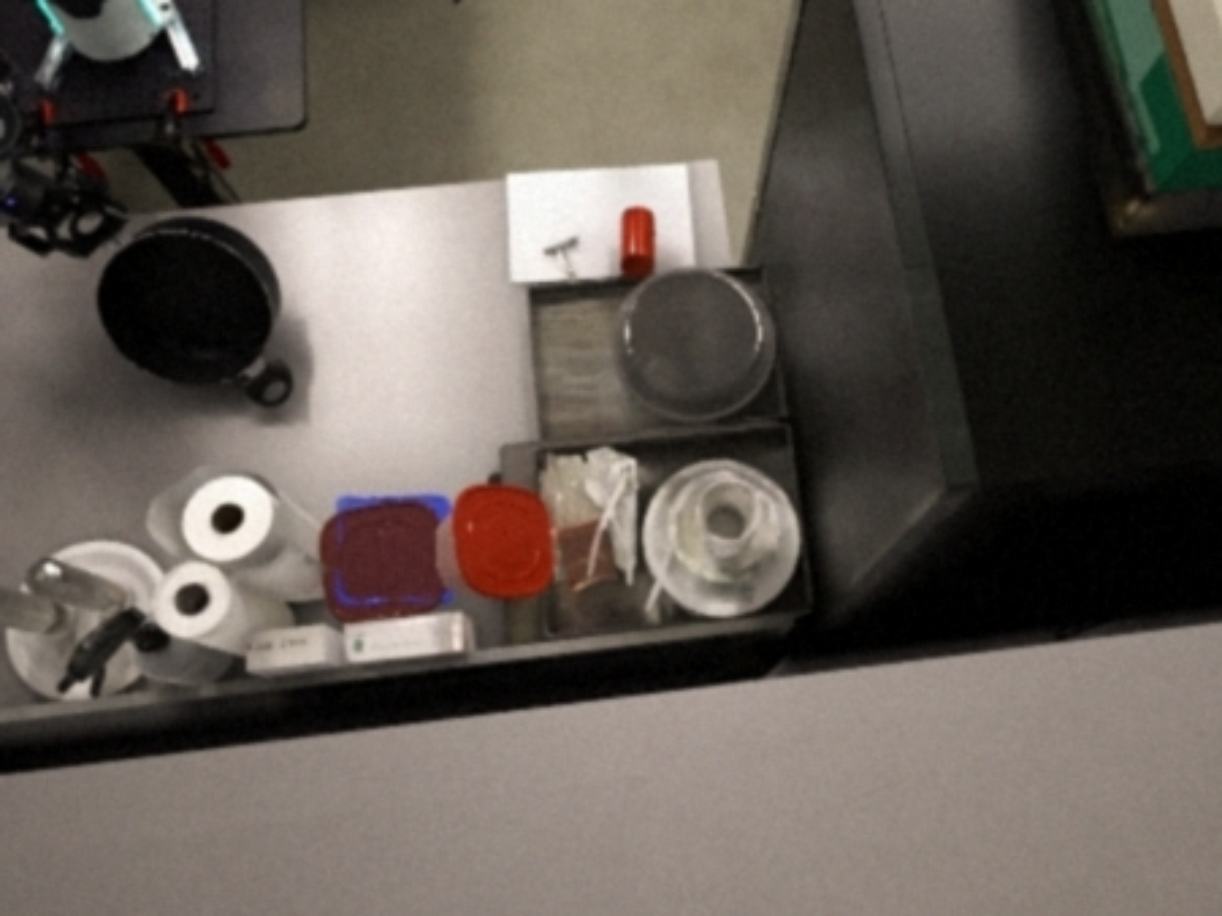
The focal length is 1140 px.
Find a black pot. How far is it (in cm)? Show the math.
Pixel: (226, 307)
Endpoints: (174, 381), (187, 217)
Apparent span = sqrt((187 - 174)^2 + (381 - 217)^2) = 165 px
Actual span: about 25.7 cm
Distance from the camera = focal length * actual span / apparent span = 1140 * 25.7 / 165 = 177.6 cm
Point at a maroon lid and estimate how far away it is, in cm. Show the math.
Pixel: (369, 567)
Endpoints: (376, 504), (388, 620)
Apparent span = sqrt((388 - 376)^2 + (620 - 504)^2) = 117 px
Actual span: about 16.6 cm
Distance from the camera = focal length * actual span / apparent span = 1140 * 16.6 / 117 = 161.7 cm
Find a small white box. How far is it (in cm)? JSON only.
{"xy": [293, 651], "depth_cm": 148.5}
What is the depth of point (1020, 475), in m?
0.98
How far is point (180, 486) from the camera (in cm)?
145.8
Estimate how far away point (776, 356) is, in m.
1.79
